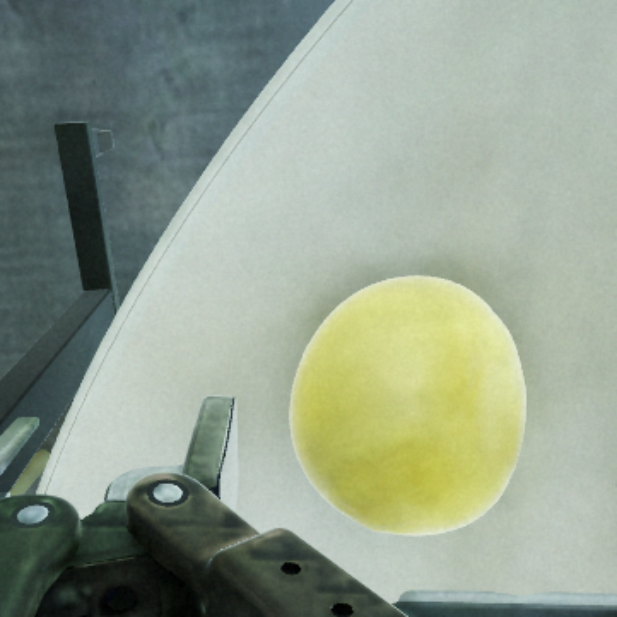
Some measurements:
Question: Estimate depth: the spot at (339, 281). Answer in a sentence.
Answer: The depth of the spot at (339, 281) is 19.2 centimeters.

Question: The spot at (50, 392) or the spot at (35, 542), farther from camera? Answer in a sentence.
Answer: Comparing how far the spot at (50, 392) and the spot at (35, 542) are from the camera, the farther is the spot at (50, 392).

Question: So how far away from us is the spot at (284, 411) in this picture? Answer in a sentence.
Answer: The estimated depth of the spot at (284, 411) from the camera is 20.2 centimeters.

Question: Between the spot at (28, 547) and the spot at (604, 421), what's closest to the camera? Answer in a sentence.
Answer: Comparing how far the spot at (28, 547) and the spot at (604, 421) are from the camera, the nearer is the spot at (28, 547).

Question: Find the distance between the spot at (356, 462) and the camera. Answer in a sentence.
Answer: Along the camera's viewing axis, the spot at (356, 462) is 15.2 centimeters out.

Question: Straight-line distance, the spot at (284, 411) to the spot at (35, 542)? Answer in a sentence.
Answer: Measured in 3D, the distance from the spot at (284, 411) to the spot at (35, 542) is 11.2 centimeters.

